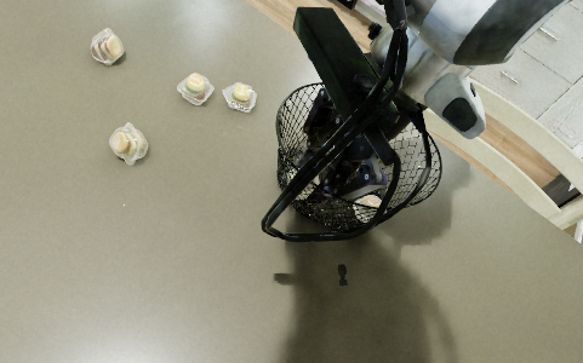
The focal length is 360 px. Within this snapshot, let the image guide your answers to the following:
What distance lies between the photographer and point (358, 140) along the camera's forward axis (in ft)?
1.24

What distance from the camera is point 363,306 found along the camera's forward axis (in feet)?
1.32

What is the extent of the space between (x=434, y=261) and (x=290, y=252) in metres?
0.20

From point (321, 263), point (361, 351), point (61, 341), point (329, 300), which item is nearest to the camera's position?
point (61, 341)

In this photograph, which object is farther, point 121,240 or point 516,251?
point 516,251

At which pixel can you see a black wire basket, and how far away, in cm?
(279, 119), 40.2 cm

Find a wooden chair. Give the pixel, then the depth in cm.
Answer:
(582,176), 64.7 cm

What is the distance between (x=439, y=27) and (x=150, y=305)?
0.34 metres

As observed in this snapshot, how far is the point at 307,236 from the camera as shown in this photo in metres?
0.30

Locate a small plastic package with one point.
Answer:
(106,46)

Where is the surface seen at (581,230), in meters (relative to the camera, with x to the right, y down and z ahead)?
(0.860, 0.146, 0.984)

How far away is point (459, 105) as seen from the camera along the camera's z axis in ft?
1.02

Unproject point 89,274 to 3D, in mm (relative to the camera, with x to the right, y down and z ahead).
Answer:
(-193, 91, 367)

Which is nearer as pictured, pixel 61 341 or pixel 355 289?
pixel 61 341

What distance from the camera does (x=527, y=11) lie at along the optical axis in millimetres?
184

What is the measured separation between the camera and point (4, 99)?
464mm

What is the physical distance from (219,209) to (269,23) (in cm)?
40.9

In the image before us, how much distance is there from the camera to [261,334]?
364 mm

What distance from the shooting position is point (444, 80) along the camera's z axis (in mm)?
299

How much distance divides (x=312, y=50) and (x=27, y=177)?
330 mm
